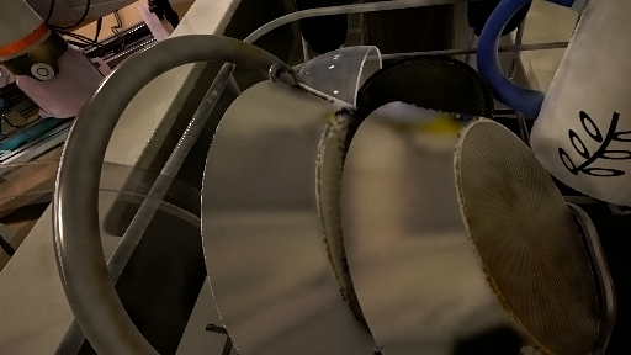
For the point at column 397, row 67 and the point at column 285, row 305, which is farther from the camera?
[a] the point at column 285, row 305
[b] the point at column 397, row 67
b
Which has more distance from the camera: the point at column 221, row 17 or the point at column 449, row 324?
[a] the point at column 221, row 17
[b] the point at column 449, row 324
a
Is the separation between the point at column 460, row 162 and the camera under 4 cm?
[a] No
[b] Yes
a
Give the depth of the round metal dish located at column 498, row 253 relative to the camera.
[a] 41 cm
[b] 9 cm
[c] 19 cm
b
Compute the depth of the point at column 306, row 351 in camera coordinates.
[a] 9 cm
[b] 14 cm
a
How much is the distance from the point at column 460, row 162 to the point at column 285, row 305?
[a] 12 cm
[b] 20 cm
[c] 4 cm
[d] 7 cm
d
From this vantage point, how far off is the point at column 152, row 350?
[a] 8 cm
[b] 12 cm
a
